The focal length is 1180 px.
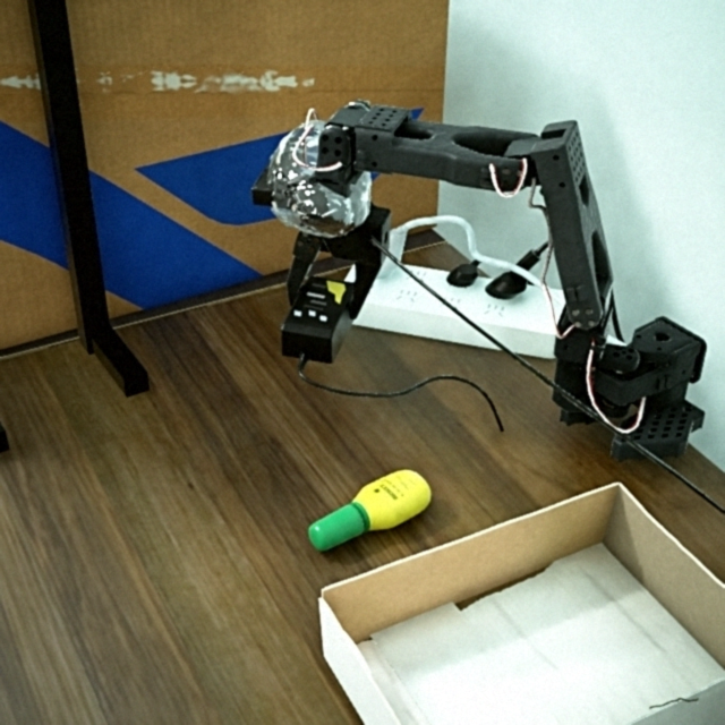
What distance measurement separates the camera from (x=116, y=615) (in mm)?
805

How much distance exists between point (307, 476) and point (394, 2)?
17.69 inches

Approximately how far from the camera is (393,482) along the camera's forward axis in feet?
2.888

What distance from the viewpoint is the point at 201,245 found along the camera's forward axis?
110.5 cm

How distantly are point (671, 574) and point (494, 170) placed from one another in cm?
30.0

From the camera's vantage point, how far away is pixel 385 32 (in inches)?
42.80

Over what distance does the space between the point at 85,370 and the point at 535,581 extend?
443 mm

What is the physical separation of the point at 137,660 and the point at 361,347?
15.32 inches

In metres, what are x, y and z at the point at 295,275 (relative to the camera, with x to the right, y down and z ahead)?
(-0.054, -0.070, 0.953)

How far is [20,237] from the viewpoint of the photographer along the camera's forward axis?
3.305ft

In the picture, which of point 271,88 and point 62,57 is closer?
point 62,57

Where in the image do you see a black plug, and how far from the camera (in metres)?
[466,273], 1.093 metres

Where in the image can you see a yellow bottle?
(372, 506)

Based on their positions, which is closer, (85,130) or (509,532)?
(509,532)

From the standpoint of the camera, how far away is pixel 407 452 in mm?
948

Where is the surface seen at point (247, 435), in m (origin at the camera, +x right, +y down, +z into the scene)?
(-0.094, 0.060, 0.963)

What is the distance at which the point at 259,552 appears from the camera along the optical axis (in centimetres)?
85.6

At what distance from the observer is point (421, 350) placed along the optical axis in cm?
106.4

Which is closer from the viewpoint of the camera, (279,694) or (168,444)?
(279,694)
